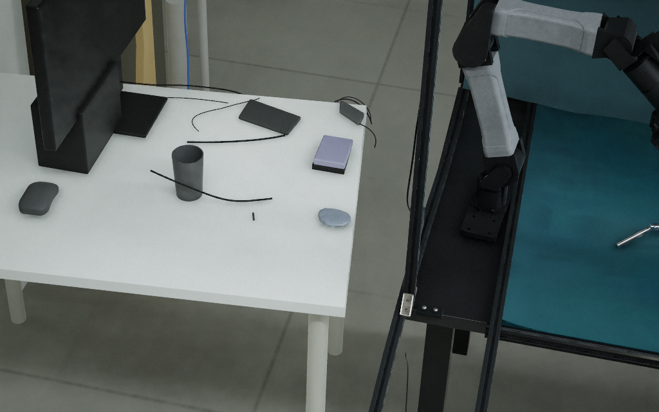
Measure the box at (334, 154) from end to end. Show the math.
Actual span ≈ 6.7 cm
Edges: (316, 151), (348, 157)
Span in the image = √((348 - 316)² + (157 - 151)²) = 33 px
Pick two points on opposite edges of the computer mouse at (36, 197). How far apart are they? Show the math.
Actual span ≈ 5.6 cm
Edges: (25, 191), (50, 204)
Span in the image = √((50 - 25)² + (204 - 191)²) = 28 px
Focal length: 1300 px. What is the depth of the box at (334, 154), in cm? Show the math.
Distance = focal length · actual span / span in the image = 1300 · 6.7 / 33 = 263.9 cm
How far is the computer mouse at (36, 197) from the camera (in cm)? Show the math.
Distance = focal length · actual span / span in the image = 1300 · 5.6 / 28 = 260.0 cm
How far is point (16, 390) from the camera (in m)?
3.122
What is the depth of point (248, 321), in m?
3.334
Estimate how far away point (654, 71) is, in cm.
222.9
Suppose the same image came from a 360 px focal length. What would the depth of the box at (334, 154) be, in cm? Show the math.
Distance = focal length · actual span / span in the image = 360 · 6.7 / 33 = 73.1 cm
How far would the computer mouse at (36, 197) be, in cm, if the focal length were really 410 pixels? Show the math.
Distance = focal length · actual span / span in the image = 410 · 5.6 / 28 = 82.0 cm
